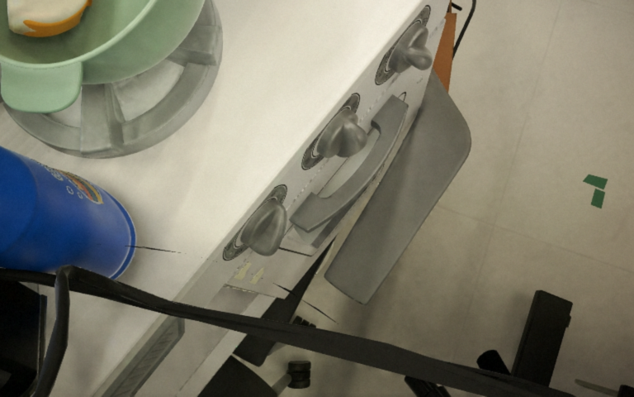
### Would you say the surface at (379, 319) lies more than 49 centimeters from where the camera is?
yes

### Would you say the oven knob at (340, 140) lies more than 50 centimeters from where the camera is?
no

### Would you say the surface at (581, 97) lies more than 200 centimeters from where the camera is?
no

### Would you say the surface at (480, 223) lies more than 50 centimeters from where the camera is?
yes

### Would you say the surface at (622, 139) lies more than 77 centimeters from where the camera is?
yes

### Would you say the surface at (601, 363) lies more than 200 centimeters from where the camera is?
no

